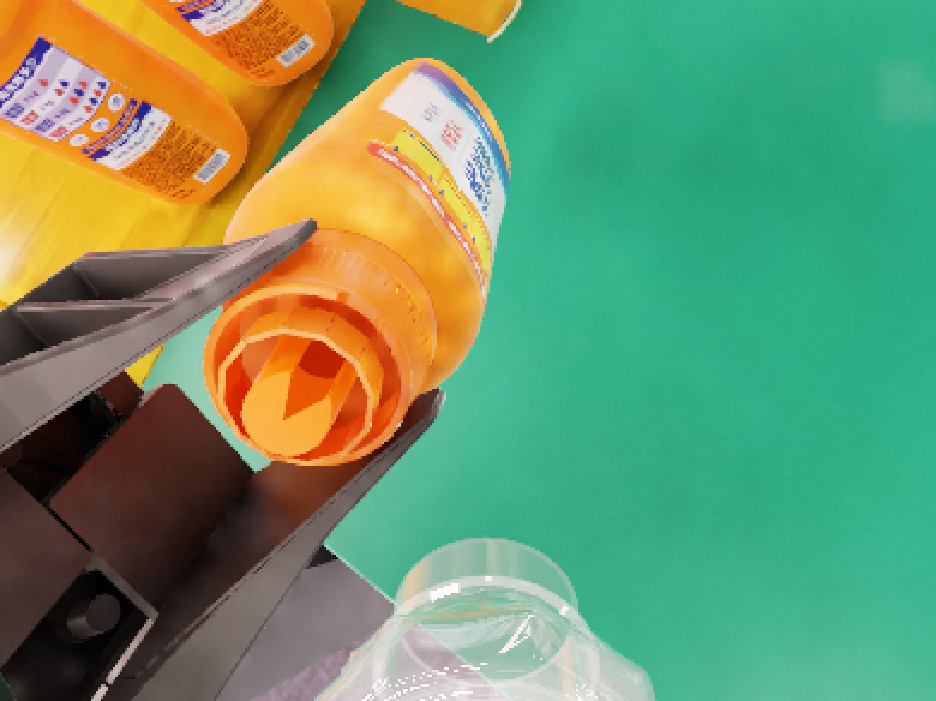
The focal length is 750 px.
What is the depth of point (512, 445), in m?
0.45
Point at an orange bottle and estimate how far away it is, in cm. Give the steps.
Pixel: (438, 210)
Endpoints: (264, 175), (460, 364)
Size in pixels = √((460 - 264)² + (364 - 175)²) = 272 px
Physical size ≈ 7.8 cm
Distance from the camera = focal length × physical size / size in pixels = 750 × 7.8 / 272 = 21.5 cm
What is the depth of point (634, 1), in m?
0.50
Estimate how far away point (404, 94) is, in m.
0.30
